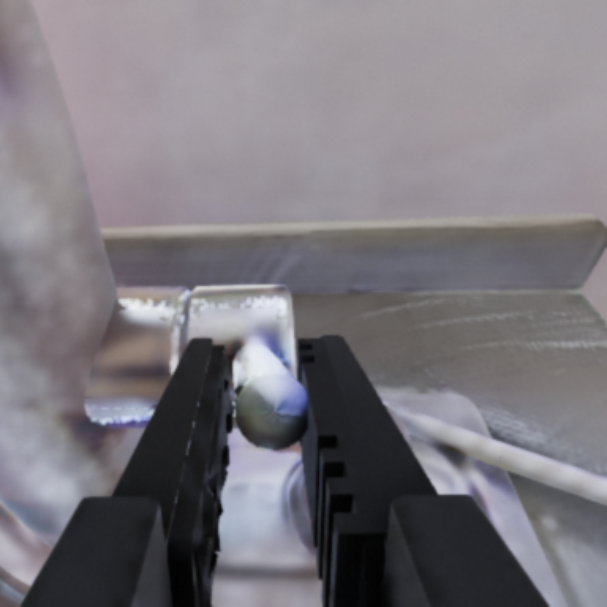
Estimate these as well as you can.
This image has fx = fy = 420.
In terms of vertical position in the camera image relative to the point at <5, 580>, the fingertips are further up.
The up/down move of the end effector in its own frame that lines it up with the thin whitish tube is 7 cm down.
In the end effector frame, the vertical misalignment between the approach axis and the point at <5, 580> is 11 cm down.
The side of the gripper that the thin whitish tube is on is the right.
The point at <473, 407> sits 16 cm from the gripper's fingertips.
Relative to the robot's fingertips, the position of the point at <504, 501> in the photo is lower.
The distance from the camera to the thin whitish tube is 16 cm.
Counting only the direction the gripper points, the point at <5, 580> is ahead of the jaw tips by 4 cm.
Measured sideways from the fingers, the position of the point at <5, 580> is 9 cm to the left.
